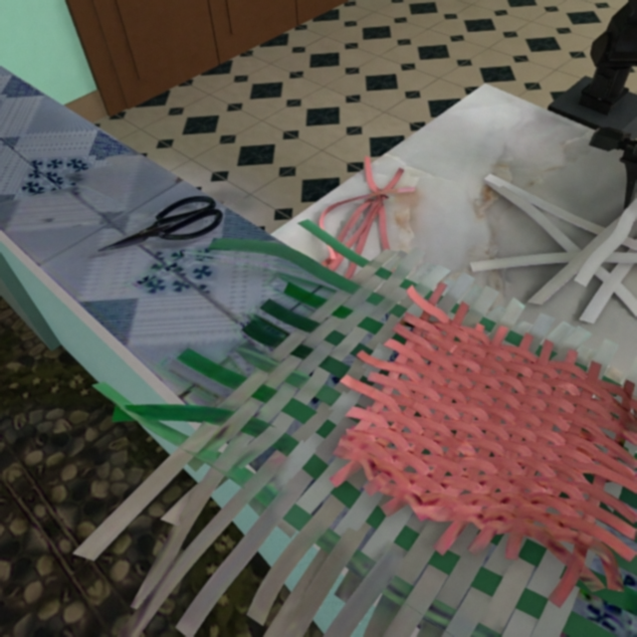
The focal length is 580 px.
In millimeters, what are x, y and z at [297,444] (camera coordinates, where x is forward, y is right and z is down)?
(555, -20, 120)

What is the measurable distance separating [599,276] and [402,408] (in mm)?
430

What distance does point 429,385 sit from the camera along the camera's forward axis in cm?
58.2

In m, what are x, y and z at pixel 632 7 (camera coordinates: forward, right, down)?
(0.938, 0.506, -0.501)

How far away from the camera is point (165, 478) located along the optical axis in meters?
0.548

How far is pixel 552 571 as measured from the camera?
464 mm

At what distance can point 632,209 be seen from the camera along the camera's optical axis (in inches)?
34.11

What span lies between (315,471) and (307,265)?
266mm

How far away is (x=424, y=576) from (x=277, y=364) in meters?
0.251

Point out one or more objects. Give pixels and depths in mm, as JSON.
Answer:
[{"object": "pink woven panel", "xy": [526, 502], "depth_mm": 494}, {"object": "black scissors", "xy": [180, 221], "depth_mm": 774}, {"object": "white strip", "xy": [623, 221], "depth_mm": 850}]

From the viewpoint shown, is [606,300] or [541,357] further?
[606,300]

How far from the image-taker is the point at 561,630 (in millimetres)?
439

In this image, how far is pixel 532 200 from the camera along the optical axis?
0.935m

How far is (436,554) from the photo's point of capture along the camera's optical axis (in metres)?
0.482

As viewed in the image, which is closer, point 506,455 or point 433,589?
point 433,589

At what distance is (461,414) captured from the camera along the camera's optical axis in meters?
0.565

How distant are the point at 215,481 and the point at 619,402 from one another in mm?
394

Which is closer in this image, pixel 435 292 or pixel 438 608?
pixel 438 608
